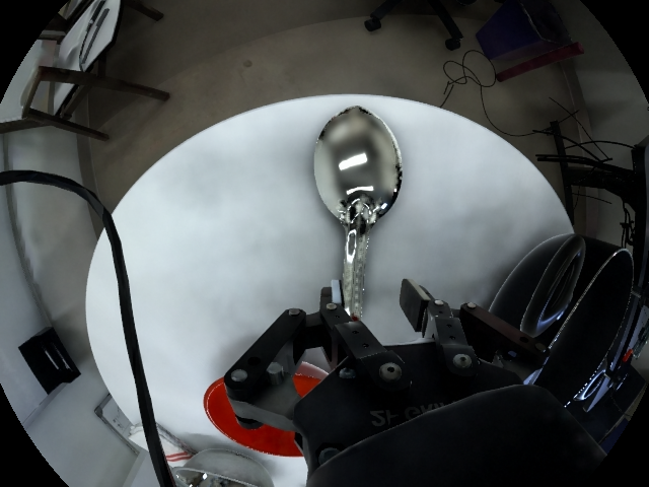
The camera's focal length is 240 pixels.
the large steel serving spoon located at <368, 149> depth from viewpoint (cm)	16.5
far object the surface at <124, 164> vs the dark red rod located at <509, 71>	surface at <124, 164>
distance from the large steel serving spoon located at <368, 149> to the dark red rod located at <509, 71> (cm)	116.8
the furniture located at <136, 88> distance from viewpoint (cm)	58.3
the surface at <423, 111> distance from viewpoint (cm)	17.7
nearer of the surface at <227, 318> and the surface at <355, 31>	surface at <227, 318>
